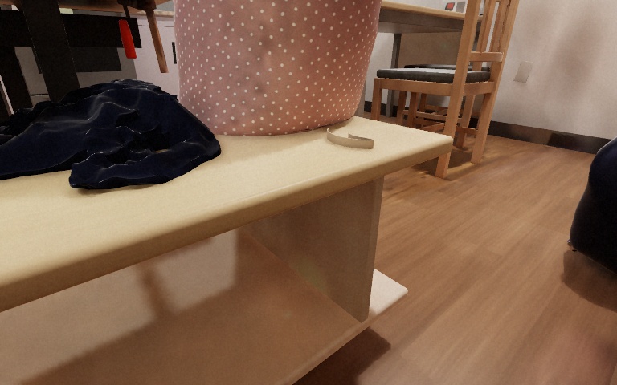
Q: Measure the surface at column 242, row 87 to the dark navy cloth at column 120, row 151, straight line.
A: approximately 19.7cm
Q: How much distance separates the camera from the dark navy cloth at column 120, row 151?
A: approximately 36.7cm
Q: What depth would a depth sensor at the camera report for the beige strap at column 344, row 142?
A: approximately 46.3cm
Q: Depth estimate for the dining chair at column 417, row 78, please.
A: approximately 155.1cm
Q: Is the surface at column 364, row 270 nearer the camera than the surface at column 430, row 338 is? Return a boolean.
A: true
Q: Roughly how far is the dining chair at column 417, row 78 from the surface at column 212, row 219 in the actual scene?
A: approximately 151.6cm
